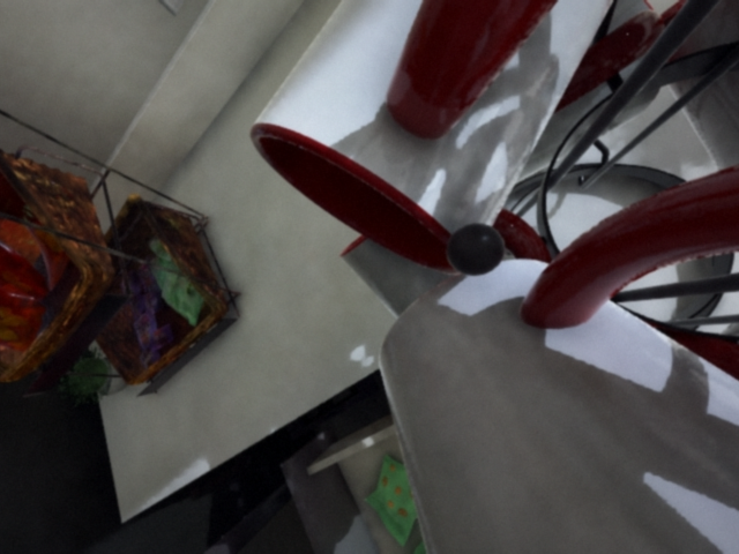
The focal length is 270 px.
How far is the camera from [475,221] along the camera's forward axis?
7.4 cm

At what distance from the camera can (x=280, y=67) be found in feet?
1.56

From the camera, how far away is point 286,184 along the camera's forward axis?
445 mm

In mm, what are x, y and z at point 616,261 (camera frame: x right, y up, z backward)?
(36, 2, -44)

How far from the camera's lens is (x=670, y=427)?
0.05 m

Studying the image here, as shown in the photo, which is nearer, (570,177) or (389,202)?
(389,202)

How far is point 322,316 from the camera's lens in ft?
1.30

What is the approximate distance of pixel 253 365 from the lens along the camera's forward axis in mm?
436

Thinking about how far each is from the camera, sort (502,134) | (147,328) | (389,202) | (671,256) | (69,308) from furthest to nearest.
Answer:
1. (147,328)
2. (69,308)
3. (389,202)
4. (502,134)
5. (671,256)

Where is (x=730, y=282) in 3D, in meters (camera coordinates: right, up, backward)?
(0.082, -0.001, -0.072)

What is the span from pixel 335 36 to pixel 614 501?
0.10 m

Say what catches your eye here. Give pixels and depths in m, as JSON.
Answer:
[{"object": "black mug tree", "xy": [662, 73], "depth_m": 0.127}]

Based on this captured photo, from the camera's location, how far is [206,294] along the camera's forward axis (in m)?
0.42

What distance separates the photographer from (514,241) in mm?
128

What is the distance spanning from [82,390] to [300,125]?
76.4cm

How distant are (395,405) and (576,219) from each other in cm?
31.3

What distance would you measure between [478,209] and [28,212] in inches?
23.10

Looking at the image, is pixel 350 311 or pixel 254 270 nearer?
pixel 350 311
